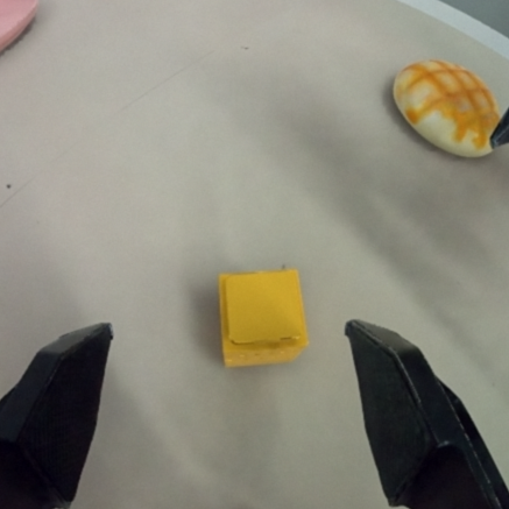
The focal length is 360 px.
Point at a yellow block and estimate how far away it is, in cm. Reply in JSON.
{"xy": [253, 329], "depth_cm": 12.4}
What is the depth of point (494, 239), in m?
0.194
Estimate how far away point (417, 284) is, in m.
0.178
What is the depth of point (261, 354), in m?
0.133
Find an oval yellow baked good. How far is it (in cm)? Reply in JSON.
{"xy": [439, 85], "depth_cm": 21.9}
